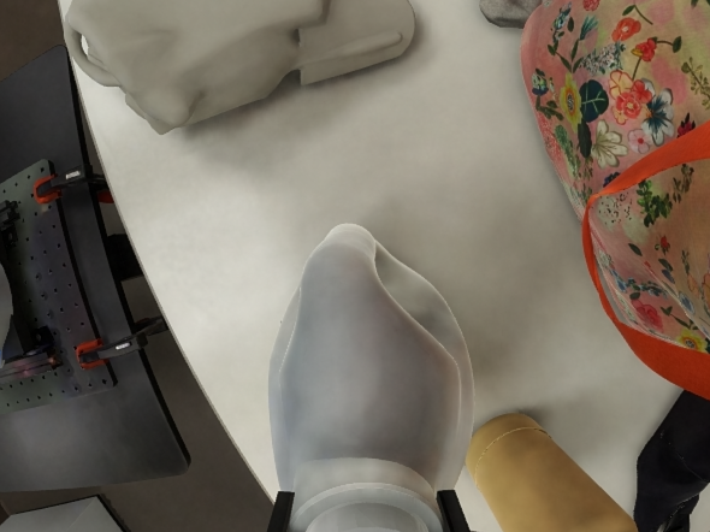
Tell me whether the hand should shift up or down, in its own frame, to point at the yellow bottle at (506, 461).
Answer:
In the gripper frame, pointing straight at the yellow bottle at (506, 461) requires the gripper to move down.
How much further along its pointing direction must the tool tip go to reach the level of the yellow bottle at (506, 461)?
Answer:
The yellow bottle at (506, 461) lies ahead of the gripper tips, along the gripper axis, by 0.18 meters.
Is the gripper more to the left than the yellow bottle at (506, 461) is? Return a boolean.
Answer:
true
